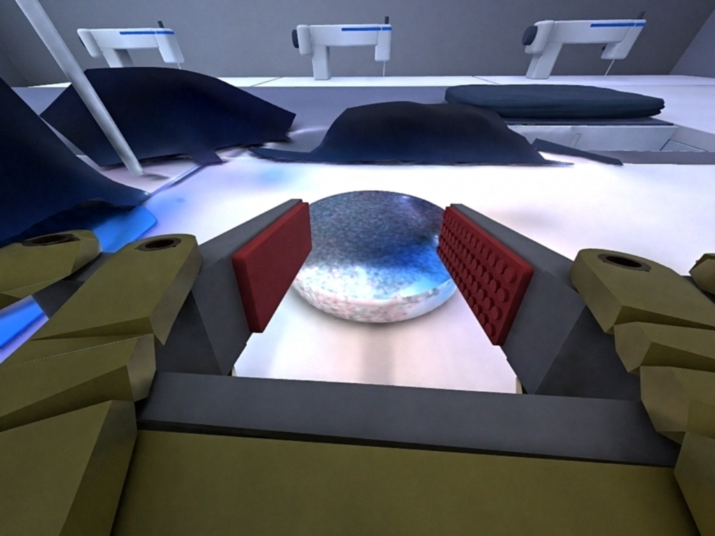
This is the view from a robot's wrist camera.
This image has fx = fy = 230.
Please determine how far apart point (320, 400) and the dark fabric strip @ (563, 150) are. around 0.551 metres
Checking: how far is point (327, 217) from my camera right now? around 0.208 metres
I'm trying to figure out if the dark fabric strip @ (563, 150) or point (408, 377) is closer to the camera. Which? point (408, 377)
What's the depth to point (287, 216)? around 0.078 metres
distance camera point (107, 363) around 0.018 metres
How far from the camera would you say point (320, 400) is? around 0.021 metres
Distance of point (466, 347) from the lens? around 0.141 metres
